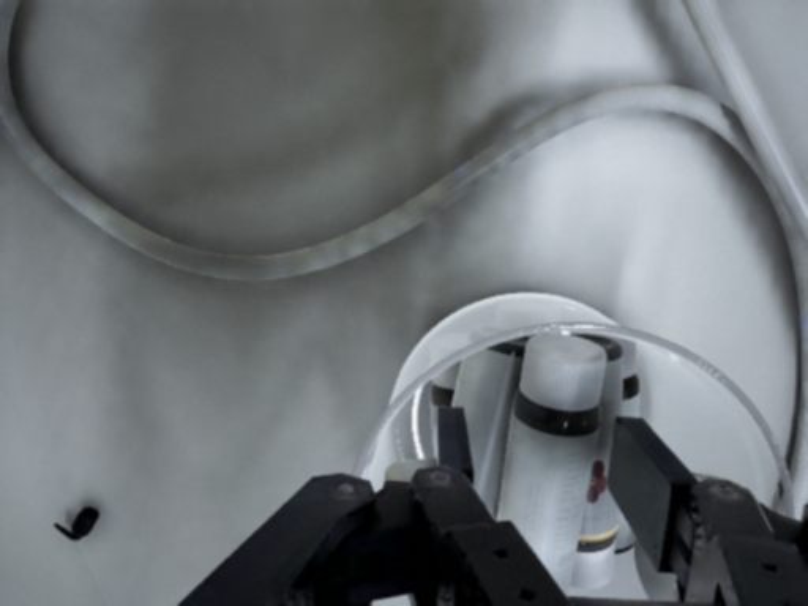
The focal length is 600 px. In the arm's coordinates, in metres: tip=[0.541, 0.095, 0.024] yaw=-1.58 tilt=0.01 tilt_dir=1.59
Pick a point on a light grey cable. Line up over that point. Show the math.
Light grey cable: pixel (748, 128)
Going straight down, the gripper lands at: (526, 420)
Offset right in the picture ≈ 0.059 m
Offset up in the picture ≈ 0.088 m
Picture right, in the arm's axes = (cos(yaw), sin(yaw)) = (cos(-1.58), sin(-1.58)) = (-0.009, -1.000)
Picture up, in the arm's axes = (-sin(yaw), cos(yaw)) = (1.000, -0.009)
Move = offset right × picture right + offset up × picture up = 0.059 × (-0.009, -1.000) + 0.088 × (1.000, -0.009) = (0.087, -0.060) m
New position = tip + move = (0.541, 0.095) + (0.087, -0.060) = (0.628, 0.035) m
Distance to move = √(0.087² + (-0.060)²) = 0.106 m
Lined up before the move (within 0.02 m)? 0.106 ≥ 0.02, so no
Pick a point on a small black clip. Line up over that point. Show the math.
Small black clip: pixel (76, 534)
Going straight down, the gripper lands at: (526, 420)
Offset right in the picture ≈ -0.165 m
Offset up in the picture ≈ -0.077 m
Picture right, in the arm's axes = (cos(yaw), sin(yaw)) = (cos(-1.58), sin(-1.58)) = (-0.009, -1.000)
Picture up, in the arm's axes = (-sin(yaw), cos(yaw)) = (1.000, -0.009)
Move = offset right × picture right + offset up × picture up = -0.165 × (-0.009, -1.000) + (-0.077) × (1.000, -0.009) = (-0.076, 0.166) m
New position = tip + move = (0.541, 0.095) + (-0.076, 0.166) = (0.465, 0.261) m
Distance to move = √((-0.076)² + 0.166²) = 0.183 m
Lined up before the move (within 0.02 m)? 0.183 ≥ 0.02, so no
